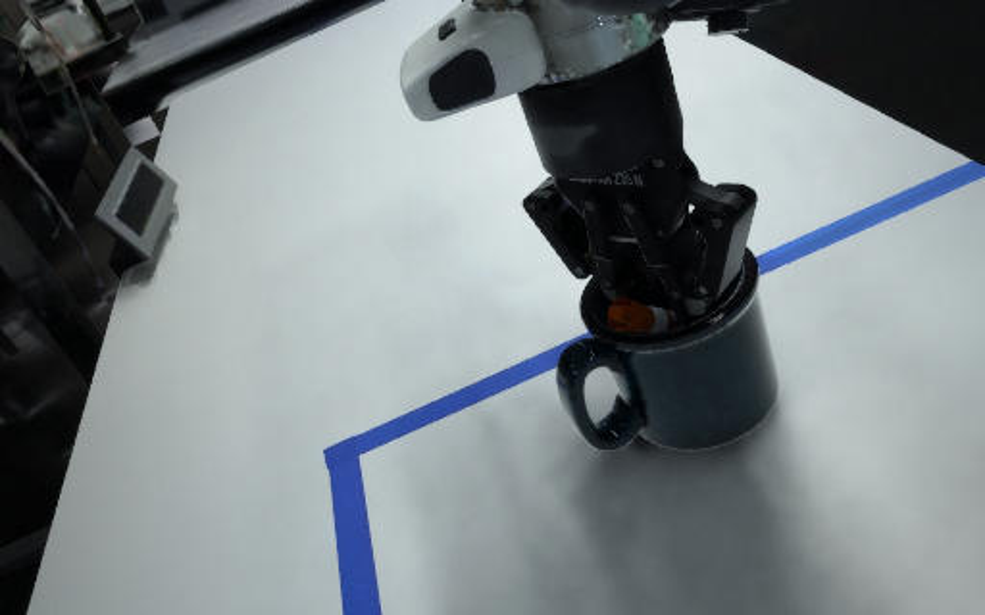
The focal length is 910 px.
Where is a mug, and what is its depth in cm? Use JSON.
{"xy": [674, 389], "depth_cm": 50.9}
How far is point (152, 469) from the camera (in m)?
0.739
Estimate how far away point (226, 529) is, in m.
0.644
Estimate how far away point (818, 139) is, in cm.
76.7
